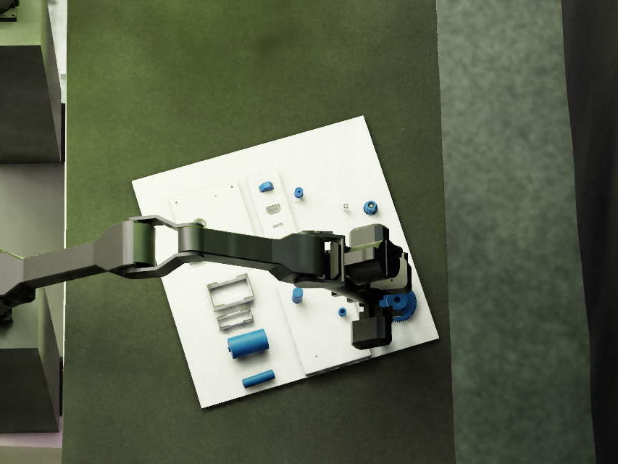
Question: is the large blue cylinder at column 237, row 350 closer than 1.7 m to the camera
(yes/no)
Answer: No.

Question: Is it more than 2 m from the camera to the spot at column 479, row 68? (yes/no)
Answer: Yes.

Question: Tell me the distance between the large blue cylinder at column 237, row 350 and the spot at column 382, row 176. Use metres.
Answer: My estimate is 0.37 m.

